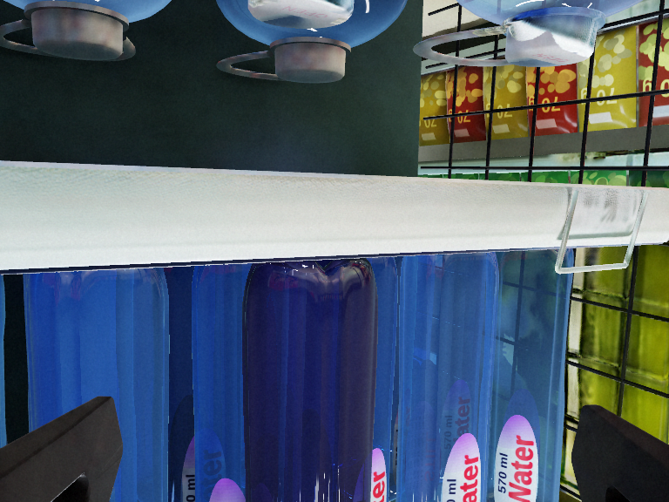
| the water jug at (x=543, y=29) depth estimate (millimetres) | 313 |
| pixel (x=84, y=57) to the water jug at (x=543, y=29) dist (millimetres) | 270 |
| distance between pixel (x=224, y=154) and pixel (x=569, y=246) (millimetres) | 287 |
| pixel (x=84, y=57) camera range (millimetres) | 359 |
| true distance pixel (x=40, y=428) to pixel (x=61, y=135) (millimetres) | 381 |
| pixel (x=118, y=46) z distance from camera (millimetres) | 341 |
